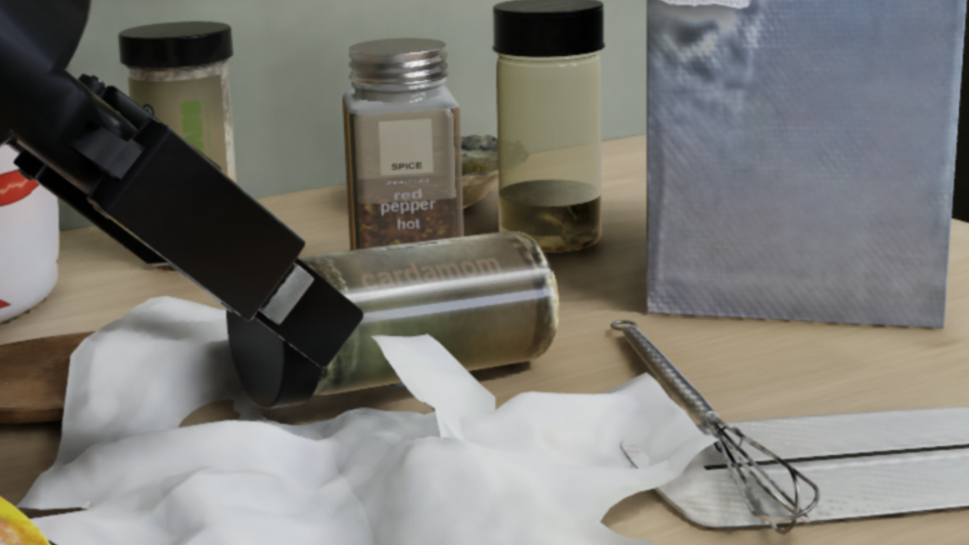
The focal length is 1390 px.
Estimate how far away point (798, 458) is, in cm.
41.6
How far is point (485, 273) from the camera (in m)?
0.476
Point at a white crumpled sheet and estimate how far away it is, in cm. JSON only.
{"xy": [487, 494], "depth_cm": 37.2}
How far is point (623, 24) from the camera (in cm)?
83.0
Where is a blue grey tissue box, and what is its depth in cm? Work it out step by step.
Position in the image: (740, 151)
Endpoints: (646, 83), (959, 99)
Apparent size = √((959 − 646)² + (99 − 83)²) = 313 px
Physical size ≈ 10.9 cm
Distance = focal length × physical size / apparent size = 1390 × 10.9 / 313 = 48.4 cm
